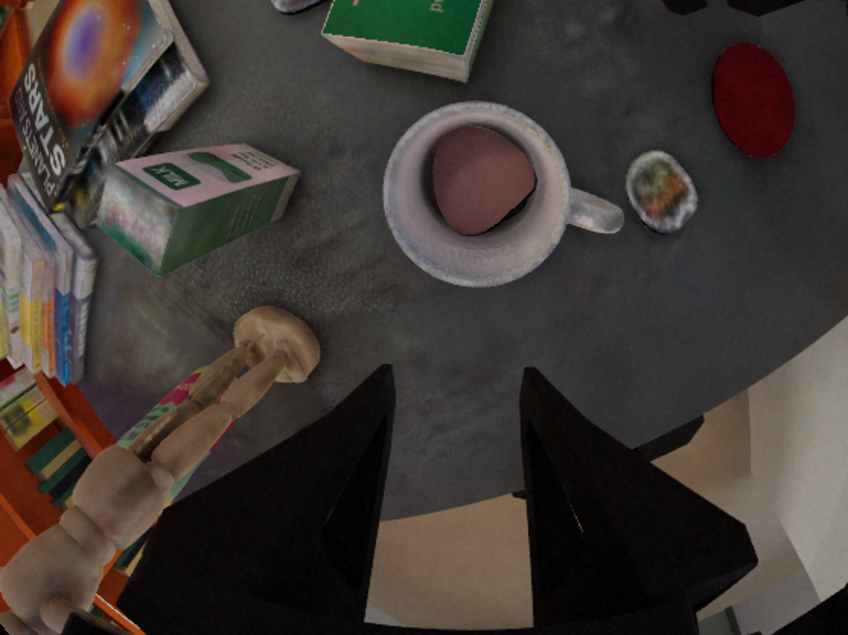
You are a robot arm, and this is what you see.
The along-axis distance from the fingertips to the white patterned mug at (551, 216) works out to 3.1 inches.
The along-axis distance from the fingertips to the red round coaster at (745, 86) works out to 6.3 inches.
The along-axis distance from the fingertips to the small oval disc at (673, 194) works out to 5.9 inches.
